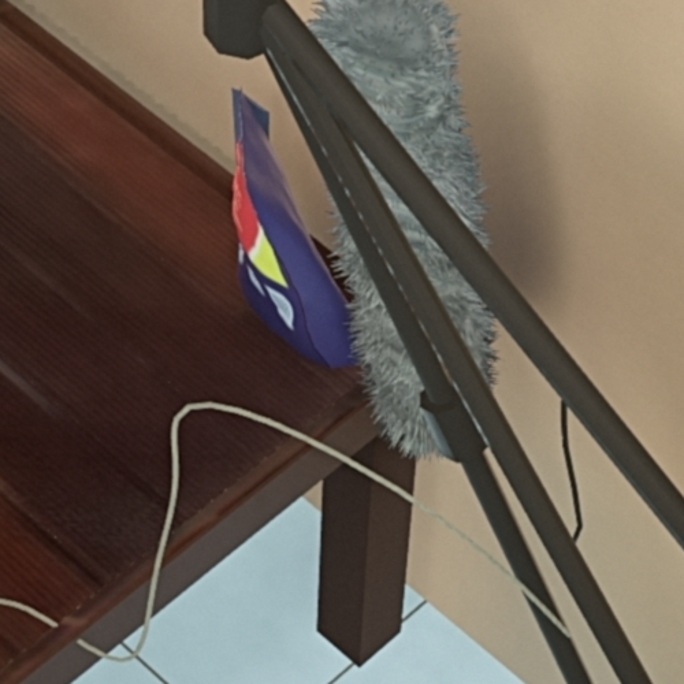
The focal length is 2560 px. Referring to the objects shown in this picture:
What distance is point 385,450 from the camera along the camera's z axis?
1887 mm

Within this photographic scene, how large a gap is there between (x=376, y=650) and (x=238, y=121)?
527 millimetres

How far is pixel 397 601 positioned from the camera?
2.087 metres

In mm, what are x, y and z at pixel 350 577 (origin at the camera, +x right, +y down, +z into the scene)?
(7, 186, 2025)

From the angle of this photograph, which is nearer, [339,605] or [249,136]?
[249,136]

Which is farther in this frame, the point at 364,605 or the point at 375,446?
the point at 364,605

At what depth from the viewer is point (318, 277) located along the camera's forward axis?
1751 mm

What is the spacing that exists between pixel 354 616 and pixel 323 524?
0.322 feet

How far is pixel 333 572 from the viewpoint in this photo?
204.3 centimetres

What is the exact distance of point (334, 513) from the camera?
1.980 m

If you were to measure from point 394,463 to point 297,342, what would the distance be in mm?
156

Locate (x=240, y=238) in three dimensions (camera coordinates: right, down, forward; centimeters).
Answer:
(-7.1, -7.2, 179.1)

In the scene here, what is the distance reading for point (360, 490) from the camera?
6.312ft

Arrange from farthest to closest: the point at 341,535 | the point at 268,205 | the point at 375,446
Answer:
1. the point at 341,535
2. the point at 375,446
3. the point at 268,205

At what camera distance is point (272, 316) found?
5.960 feet

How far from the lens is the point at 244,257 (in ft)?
5.960

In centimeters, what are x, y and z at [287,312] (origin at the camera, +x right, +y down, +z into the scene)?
(-3.8, -2.1, 178.9)

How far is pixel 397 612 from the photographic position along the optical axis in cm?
210.2

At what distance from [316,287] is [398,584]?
0.394 m

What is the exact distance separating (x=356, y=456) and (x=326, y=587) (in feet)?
0.682

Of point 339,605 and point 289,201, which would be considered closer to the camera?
point 289,201

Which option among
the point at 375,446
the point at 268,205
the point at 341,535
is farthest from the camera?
the point at 341,535

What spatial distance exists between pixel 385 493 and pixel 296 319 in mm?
210
